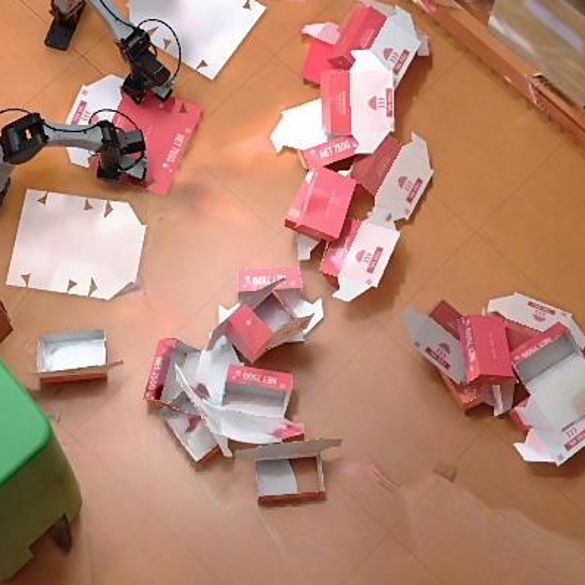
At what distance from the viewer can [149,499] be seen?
12.719 feet

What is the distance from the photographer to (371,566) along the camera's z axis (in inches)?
150.90

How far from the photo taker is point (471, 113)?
13.900 feet

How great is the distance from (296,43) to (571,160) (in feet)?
2.916

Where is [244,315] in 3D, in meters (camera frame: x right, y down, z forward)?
(-0.124, 0.059, 3.753)

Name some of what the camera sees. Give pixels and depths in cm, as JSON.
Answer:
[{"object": "white box blank", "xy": [219, 22], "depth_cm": 430.0}, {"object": "open box", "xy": [278, 484], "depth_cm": 389.2}, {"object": "green plastic stool", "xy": [6, 443], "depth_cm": 312.2}]

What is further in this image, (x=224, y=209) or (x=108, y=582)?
(x=224, y=209)

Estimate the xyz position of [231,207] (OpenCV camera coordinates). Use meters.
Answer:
(-0.174, -0.242, 4.132)

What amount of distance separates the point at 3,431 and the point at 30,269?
3.294ft

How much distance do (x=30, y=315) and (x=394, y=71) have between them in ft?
4.025

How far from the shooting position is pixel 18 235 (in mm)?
4089

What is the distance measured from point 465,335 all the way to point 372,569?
2.183ft

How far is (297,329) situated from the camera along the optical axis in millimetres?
3892

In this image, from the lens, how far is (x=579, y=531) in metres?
3.870

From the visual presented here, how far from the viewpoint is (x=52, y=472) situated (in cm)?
333.5

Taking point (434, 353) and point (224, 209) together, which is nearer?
point (434, 353)

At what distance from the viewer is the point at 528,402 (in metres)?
3.843
